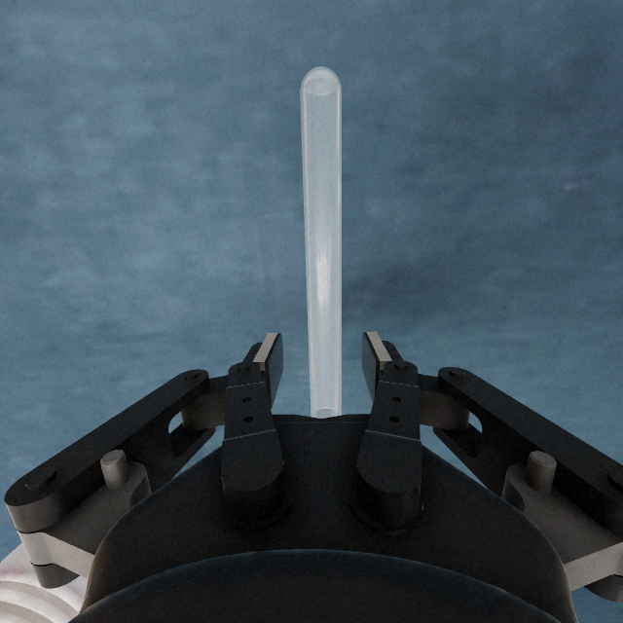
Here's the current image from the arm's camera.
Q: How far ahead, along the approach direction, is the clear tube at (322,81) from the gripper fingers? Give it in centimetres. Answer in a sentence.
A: The approach-axis offset between the TCP and the clear tube at (322,81) is 2.3 cm.
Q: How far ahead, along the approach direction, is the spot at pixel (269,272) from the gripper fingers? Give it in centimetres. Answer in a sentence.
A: The approach-axis offset between the TCP and the spot at pixel (269,272) is 4.4 cm.
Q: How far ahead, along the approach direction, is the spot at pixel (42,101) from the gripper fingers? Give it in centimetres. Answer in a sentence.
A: The approach-axis offset between the TCP and the spot at pixel (42,101) is 4.5 cm.
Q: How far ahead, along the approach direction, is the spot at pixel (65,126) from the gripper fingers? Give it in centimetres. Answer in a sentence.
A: The approach-axis offset between the TCP and the spot at pixel (65,126) is 4.4 cm.
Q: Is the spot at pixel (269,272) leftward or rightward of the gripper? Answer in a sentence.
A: In this image, the spot at pixel (269,272) sits on the gripper's left.
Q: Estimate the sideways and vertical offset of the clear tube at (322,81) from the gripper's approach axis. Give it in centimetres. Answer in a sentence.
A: Aligning the claw with the clear tube at (322,81) in the end effector's frame takes 0.1 cm to the left and 12.9 cm up.
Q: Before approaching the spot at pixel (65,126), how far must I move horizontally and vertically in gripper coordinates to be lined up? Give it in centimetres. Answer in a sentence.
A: The in-plane displacement from the gripper axis to the spot at pixel (65,126) amounts to 14.7 cm to the left and 11.8 cm up.
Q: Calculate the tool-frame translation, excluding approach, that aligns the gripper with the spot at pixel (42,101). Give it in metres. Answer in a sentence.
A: The in-plane displacement from the gripper axis to the spot at pixel (42,101) amounts to 0.158 m to the left and 0.130 m up.
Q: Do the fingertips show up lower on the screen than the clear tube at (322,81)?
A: Yes.
